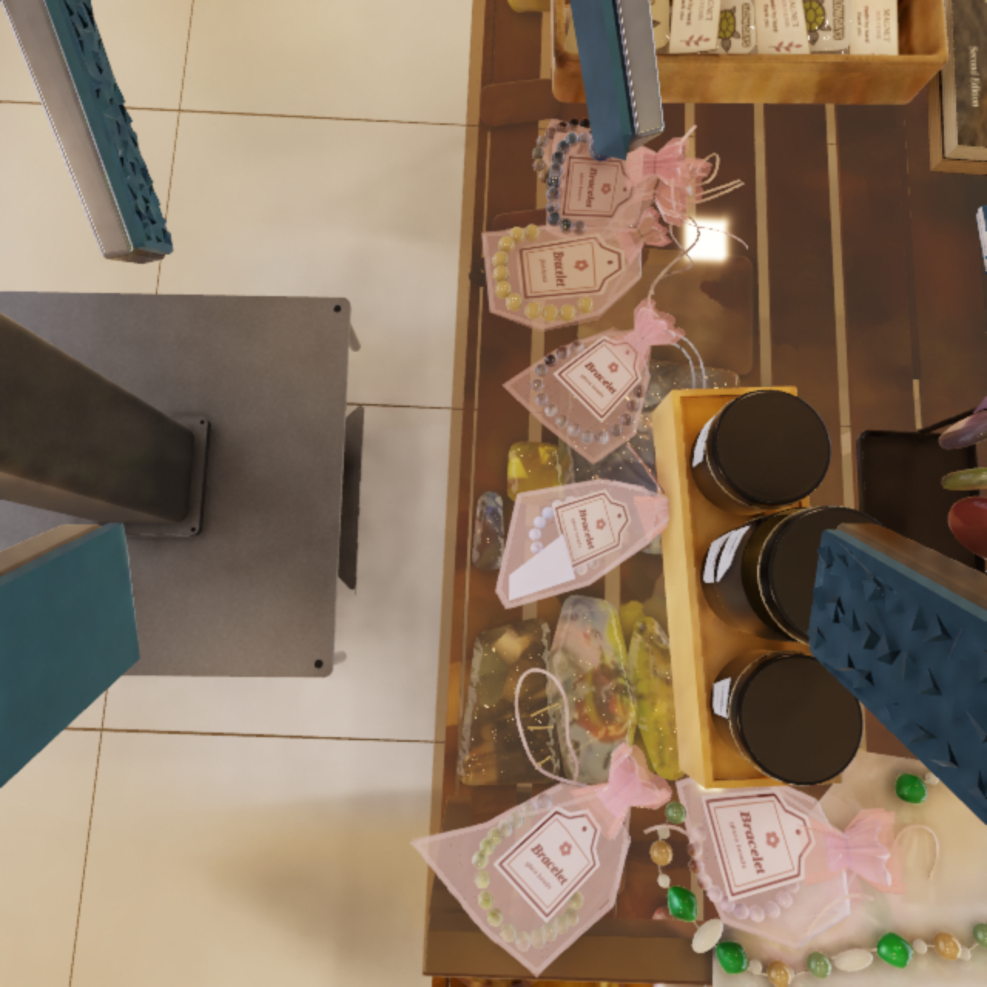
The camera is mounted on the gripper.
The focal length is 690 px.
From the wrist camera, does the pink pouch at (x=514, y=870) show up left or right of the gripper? Right
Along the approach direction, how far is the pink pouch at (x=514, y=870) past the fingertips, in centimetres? 26 cm
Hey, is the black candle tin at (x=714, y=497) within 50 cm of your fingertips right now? Yep
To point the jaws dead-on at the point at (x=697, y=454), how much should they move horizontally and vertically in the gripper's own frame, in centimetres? 13 cm to the right and 3 cm down
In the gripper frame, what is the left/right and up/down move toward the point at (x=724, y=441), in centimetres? 13 cm to the right and 2 cm down
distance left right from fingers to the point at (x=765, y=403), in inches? 6 in to the right
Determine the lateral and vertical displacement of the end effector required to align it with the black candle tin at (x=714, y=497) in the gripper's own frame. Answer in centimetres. 14 cm to the right and 6 cm down
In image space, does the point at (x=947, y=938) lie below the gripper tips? Yep
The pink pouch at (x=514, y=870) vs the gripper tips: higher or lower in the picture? Lower
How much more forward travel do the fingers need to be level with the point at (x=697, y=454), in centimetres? 31 cm
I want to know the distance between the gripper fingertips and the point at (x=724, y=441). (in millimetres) 312 mm
